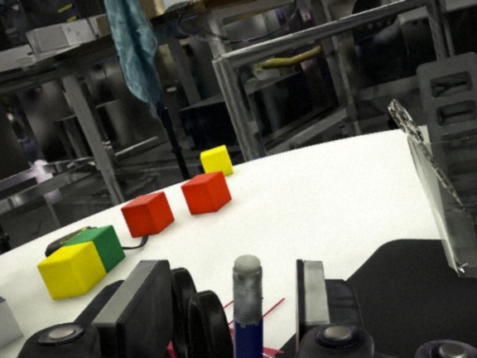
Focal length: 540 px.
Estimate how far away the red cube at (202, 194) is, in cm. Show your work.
True size ~ 6.8 cm
Opposite edges: (185, 200), (227, 186)
Size in pixels = sqrt((227 - 185)**2 + (200 - 186)**2) = 44 px
Depth = focal length * true size / size in pixels = 540 * 6.8 / 44 = 83.5 cm
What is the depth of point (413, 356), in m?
0.358
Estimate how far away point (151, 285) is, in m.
0.121
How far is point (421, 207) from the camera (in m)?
0.607
